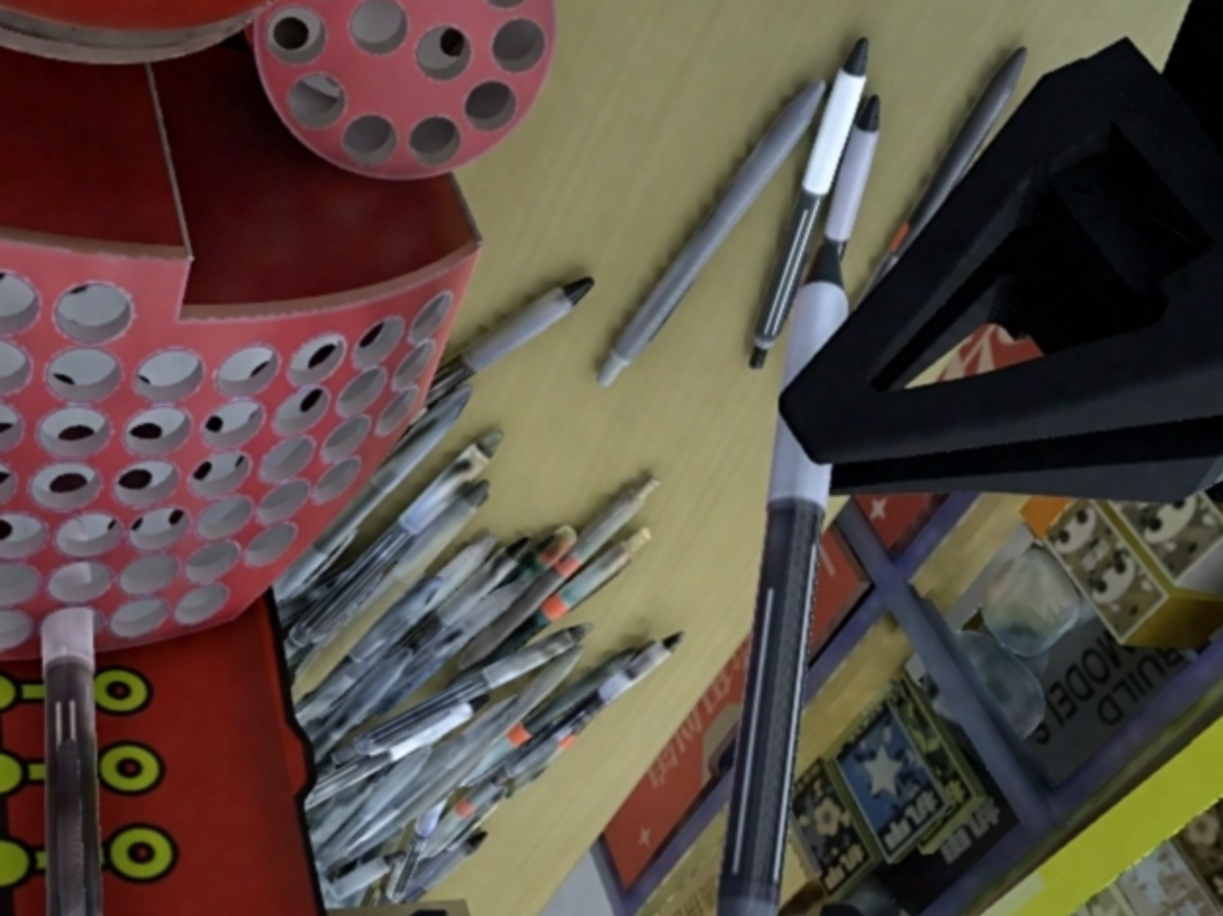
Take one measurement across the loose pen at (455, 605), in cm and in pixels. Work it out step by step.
Real size ~ 8.0 cm
Edge pixels: (409, 648), (531, 537)
Size in the image = sqrt((531 - 409)**2 + (648 - 537)**2) = 165 px
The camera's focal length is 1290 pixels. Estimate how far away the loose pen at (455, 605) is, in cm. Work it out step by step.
Depth = focal length * real size / size in the image = 1290 * 8.0 / 165 = 62.5 cm
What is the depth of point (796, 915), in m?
1.741
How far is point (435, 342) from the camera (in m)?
0.329
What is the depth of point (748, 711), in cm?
21.0
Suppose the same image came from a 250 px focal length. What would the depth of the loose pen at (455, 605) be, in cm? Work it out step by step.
Depth = focal length * real size / size in the image = 250 * 8.0 / 165 = 12.1 cm
